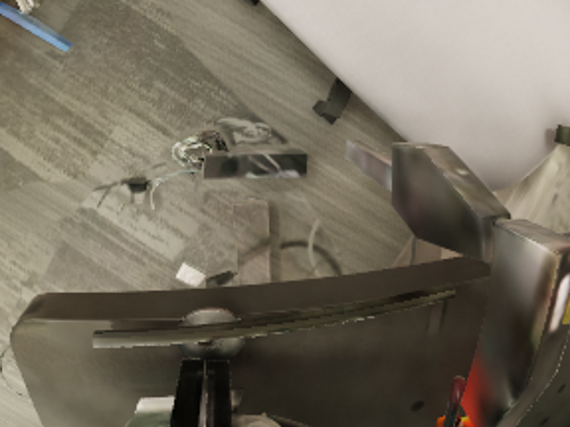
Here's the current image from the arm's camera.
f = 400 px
Query: Could you estimate how far the gray chair at (531, 2) is from the camera? [cm]
Result: 33 centimetres
Query: For this image, determine the depth of the surface at (262, 392). [cm]
Result: 14 centimetres
Query: Which has the larger depth value, the surface at (347, 364) or the surface at (99, 281)?
Result: the surface at (99, 281)
